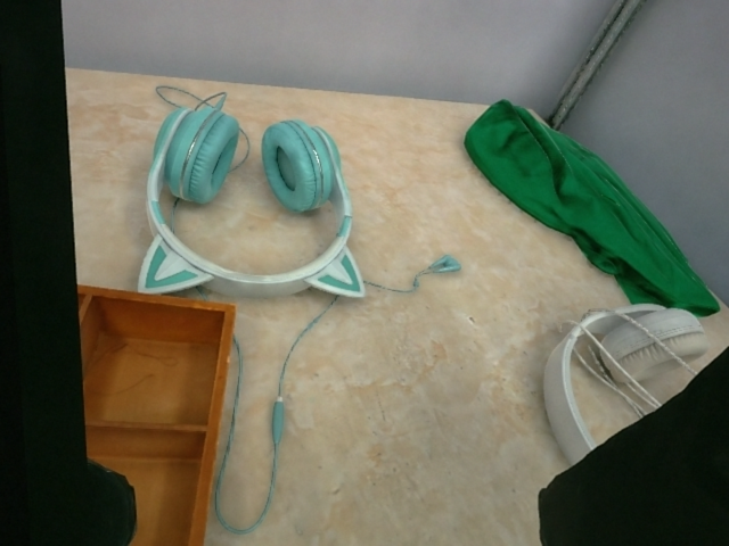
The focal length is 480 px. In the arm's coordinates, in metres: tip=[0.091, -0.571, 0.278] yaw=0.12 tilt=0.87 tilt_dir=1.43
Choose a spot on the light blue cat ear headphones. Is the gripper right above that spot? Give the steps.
Light blue cat ear headphones: at (212, 141)
Where the gripper would land: below the image
Offset right in the image: about -0.085 m
Offset up in the image: about 0.314 m
Image right, in the arm's axes = (cos(yaw), sin(yaw)) = (cos(0.12), sin(0.12)) = (0.993, 0.120)
Image up, in the arm's axes = (-sin(yaw), cos(yaw)) = (-0.120, 0.993)
Move = offset right * image right + offset up * image up = -0.085 * (0.993, 0.120) + 0.314 * (-0.120, 0.993) = (-0.122, 0.302) m
New position = tip + move = (0.091, -0.571) + (-0.122, 0.302) = (-0.031, -0.269) m
Length of the move = sqrt((-0.122)^2 + 0.302^2) = 0.326 m
Lined up (within 0.02 m)? 0.326 >= 0.02, so no
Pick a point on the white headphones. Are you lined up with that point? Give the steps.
White headphones: at (637, 361)
Where the gripper would land: below the image
Offset right in the image: about 0.299 m
Offset up in the image: about 0.186 m
Image right, in the arm's axes = (cos(yaw), sin(yaw)) = (cos(0.12), sin(0.12)) = (0.993, 0.120)
Image up, in the arm's axes = (-sin(yaw), cos(yaw)) = (-0.120, 0.993)
Move = offset right * image right + offset up * image up = 0.299 * (0.993, 0.120) + 0.186 * (-0.120, 0.993) = (0.275, 0.221) m
New position = tip + move = (0.091, -0.571) + (0.275, 0.221) = (0.366, -0.350) m
Length of the move = sqrt(0.275^2 + 0.221^2) = 0.353 m
Lined up (within 0.02 m)? 0.353 >= 0.02, so no
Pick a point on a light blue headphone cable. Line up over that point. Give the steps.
Light blue headphone cable: at (279, 419)
Where the gripper would land: below the image
Offset right in the image: about 0.007 m
Offset up in the image: about 0.112 m
Image right, in the arm's axes = (cos(yaw), sin(yaw)) = (cos(0.12), sin(0.12)) = (0.993, 0.120)
Image up, in the arm's axes = (-sin(yaw), cos(yaw)) = (-0.120, 0.993)
Move = offset right * image right + offset up * image up = 0.007 * (0.993, 0.120) + 0.112 * (-0.120, 0.993) = (-0.006, 0.112) m
New position = tip + move = (0.091, -0.571) + (-0.006, 0.112) = (0.085, -0.459) m
Length of the move = sqrt((-0.006)^2 + 0.112^2) = 0.112 m
Lined up to begin with (within 0.02 m)? 0.112 >= 0.02, so no
